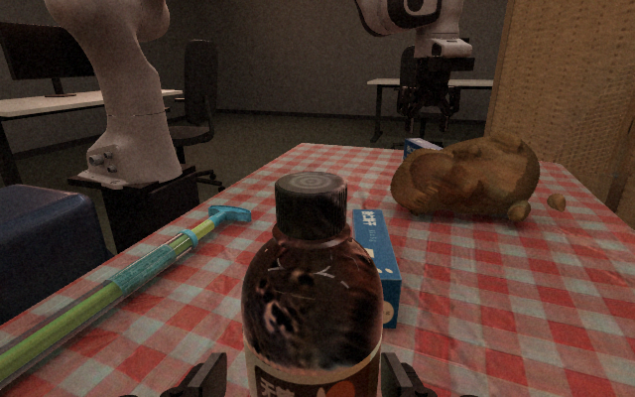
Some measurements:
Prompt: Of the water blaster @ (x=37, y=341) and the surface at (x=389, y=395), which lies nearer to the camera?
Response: The surface at (x=389, y=395).

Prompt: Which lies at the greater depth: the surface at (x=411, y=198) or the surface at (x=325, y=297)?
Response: The surface at (x=411, y=198).

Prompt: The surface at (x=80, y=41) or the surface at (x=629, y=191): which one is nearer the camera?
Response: The surface at (x=80, y=41).

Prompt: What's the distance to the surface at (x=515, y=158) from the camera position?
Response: Approximately 51.7 centimetres.

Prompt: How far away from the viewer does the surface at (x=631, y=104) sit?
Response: Approximately 71.7 centimetres.

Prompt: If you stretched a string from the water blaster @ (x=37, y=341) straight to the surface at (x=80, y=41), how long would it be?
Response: Approximately 52.5 centimetres.

